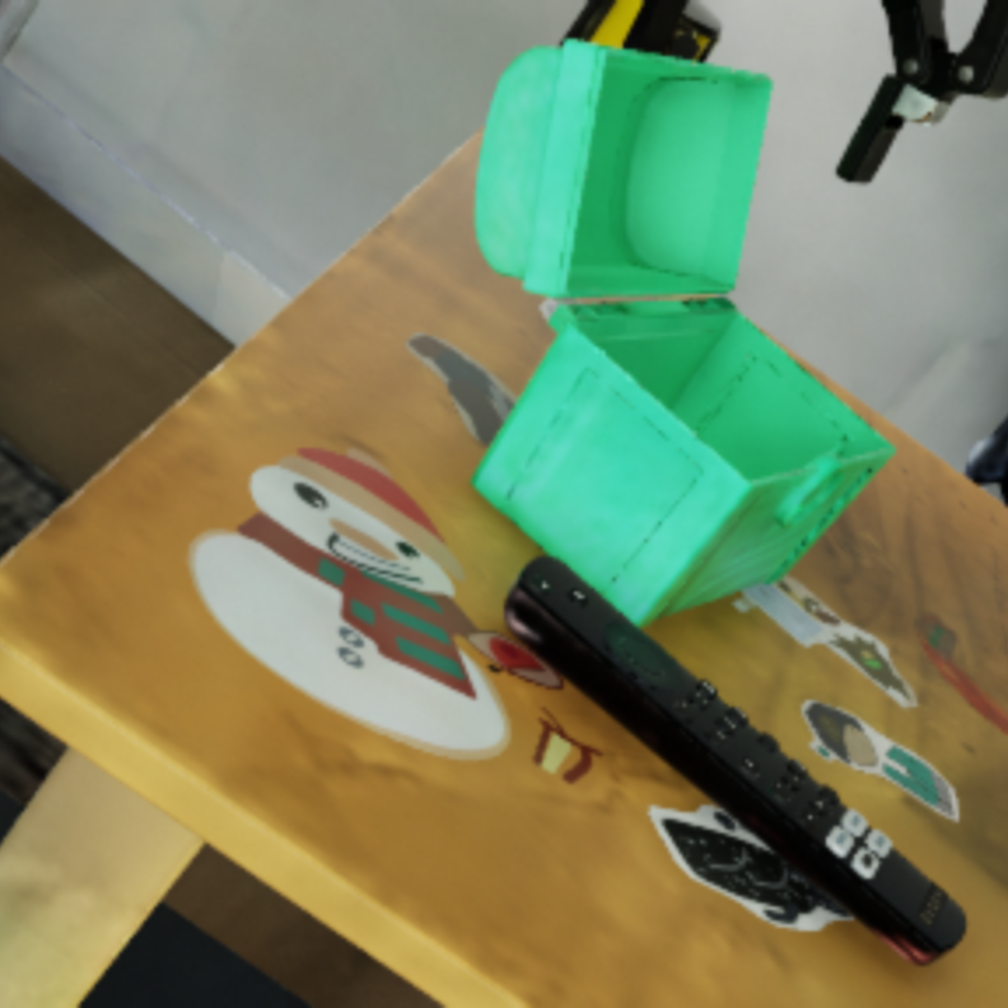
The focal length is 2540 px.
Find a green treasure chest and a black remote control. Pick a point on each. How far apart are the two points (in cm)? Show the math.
Green treasure chest: at (649, 505), depth ≈ 74.4 cm
Black remote control: at (904, 922), depth ≈ 67.5 cm
Difference across the image ≈ 13.0 cm
Depth difference = 74.4 - 67.5 = 6.9 cm
Straight-line distance = sqrt(difference across the image^2 + depth difference^2) = sqrt(13.0^2 + 6.9^2) = 14.7 cm
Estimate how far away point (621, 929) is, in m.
0.606
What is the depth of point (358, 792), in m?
0.582
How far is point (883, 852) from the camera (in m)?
0.695
